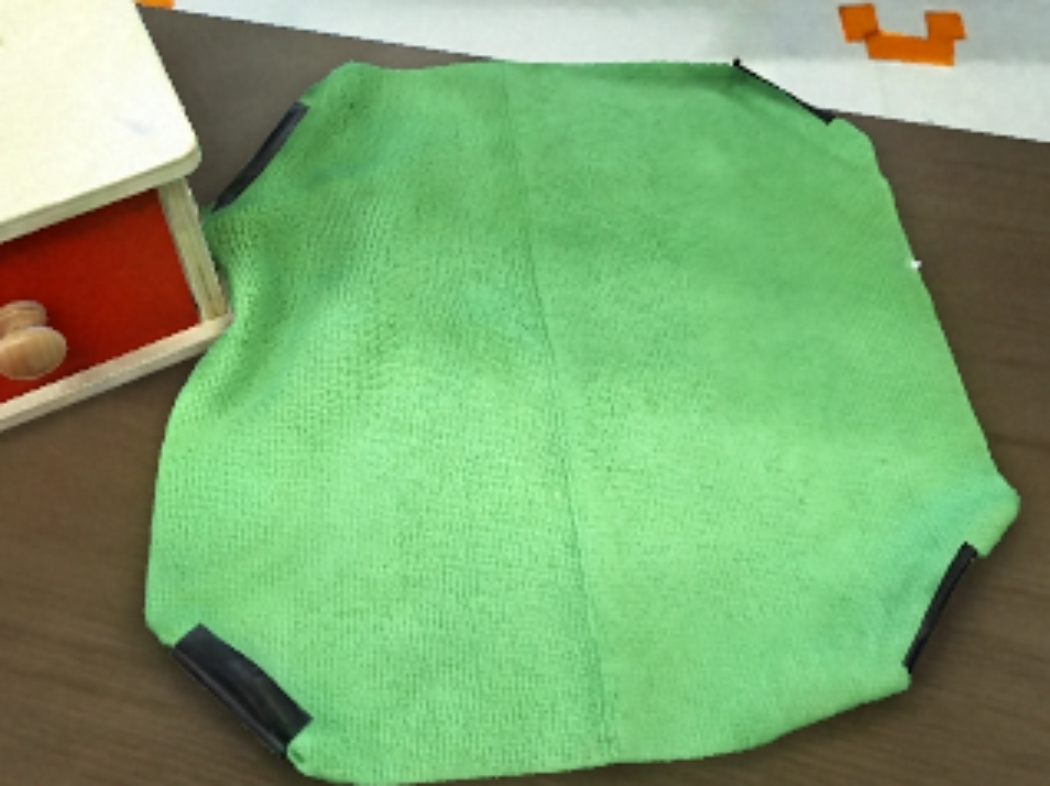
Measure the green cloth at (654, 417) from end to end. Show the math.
True size ≈ 29.1 cm
Opposite edges: (165, 428), (973, 411)
Size in pixels = √((973 - 165)² + (428 - 411)²) = 808 px
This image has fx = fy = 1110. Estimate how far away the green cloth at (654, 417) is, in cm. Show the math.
Depth = focal length · true size / size in pixels = 1110 · 29.1 / 808 = 40.0 cm
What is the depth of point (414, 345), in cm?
42.1
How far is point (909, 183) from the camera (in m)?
0.46
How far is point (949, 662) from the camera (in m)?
0.35
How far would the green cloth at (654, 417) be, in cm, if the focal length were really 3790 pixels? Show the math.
Depth = focal length · true size / size in pixels = 3790 · 29.1 / 808 = 136.5 cm
